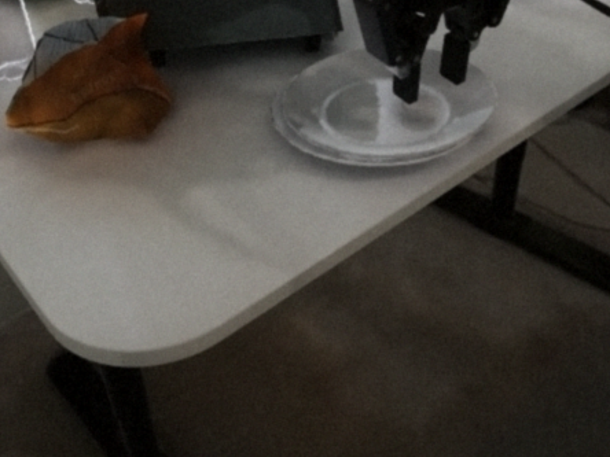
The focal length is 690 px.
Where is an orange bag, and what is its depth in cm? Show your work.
Pixel: (83, 92)
Endpoints: (20, 86), (156, 73)
Apparent size = √((156 − 20)² + (86 − 73)²) = 137 px
Real size ≈ 12.4 cm
Distance = focal length × real size / apparent size = 690 × 12.4 / 137 = 62.5 cm
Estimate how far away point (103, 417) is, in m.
1.192
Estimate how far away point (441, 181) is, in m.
0.501
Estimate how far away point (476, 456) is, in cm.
108.8
